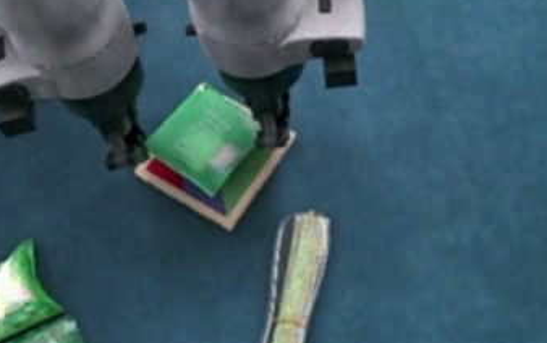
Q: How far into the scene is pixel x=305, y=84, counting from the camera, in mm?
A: 905 mm.
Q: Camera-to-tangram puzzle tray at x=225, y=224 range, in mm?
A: 842 mm.
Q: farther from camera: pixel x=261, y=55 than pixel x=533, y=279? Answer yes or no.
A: No.
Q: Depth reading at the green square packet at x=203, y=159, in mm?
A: 840 mm.
